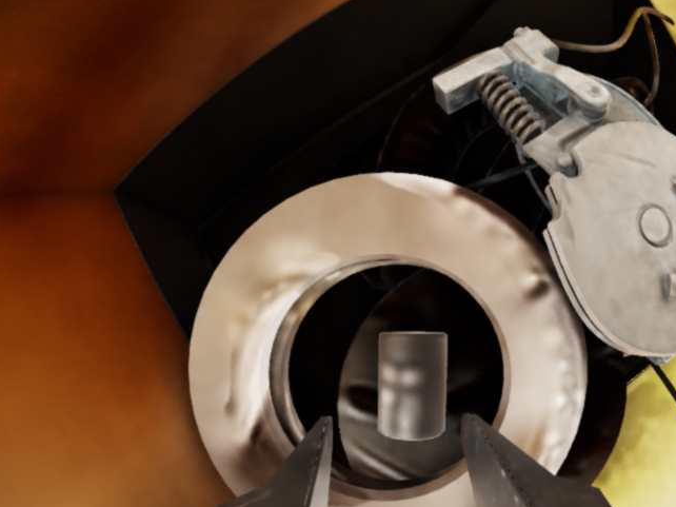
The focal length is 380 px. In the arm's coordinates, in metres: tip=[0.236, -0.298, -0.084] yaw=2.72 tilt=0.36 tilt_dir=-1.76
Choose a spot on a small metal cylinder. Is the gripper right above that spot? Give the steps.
Small metal cylinder: pixel (420, 397)
Where the gripper would land: (398, 416)
Offset right in the image: about 0.005 m
Offset up in the image: about 0.004 m
Image right, in the arm's axes = (cos(yaw), sin(yaw)) = (cos(2.72), sin(2.72)) = (-0.912, 0.409)
Image up, in the arm's axes = (-sin(yaw), cos(yaw)) = (-0.409, -0.912)
Move = offset right * image right + offset up * image up = 0.005 * (-0.912, 0.409) + 0.004 * (-0.409, -0.912) = (-0.006, -0.002) m
New position = tip + move = (0.236, -0.298) + (-0.006, -0.002) = (0.230, -0.300) m
Length of the move = sqrt((-0.006)^2 + (-0.002)^2) = 0.006 m
Lined up (within 0.02 m)? 0.006 < 0.02, so yes
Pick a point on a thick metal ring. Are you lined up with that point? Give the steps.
Thick metal ring: pixel (289, 418)
Where the gripper would land: (398, 416)
Offset right in the image: about -0.029 m
Offset up in the image: about -0.004 m
Image right, in the arm's axes = (cos(yaw), sin(yaw)) = (cos(2.72), sin(2.72)) = (-0.912, 0.409)
Image up, in the arm's axes = (-sin(yaw), cos(yaw)) = (-0.409, -0.912)
Move = offset right * image right + offset up * image up = -0.029 * (-0.912, 0.409) + (-0.004) * (-0.409, -0.912) = (0.028, -0.008) m
New position = tip + move = (0.236, -0.298) + (0.028, -0.008) = (0.264, -0.306) m
Length of the move = sqrt(0.028^2 + (-0.008)^2) = 0.029 m
Lined up (within 0.02 m)? 0.029 >= 0.02, so no
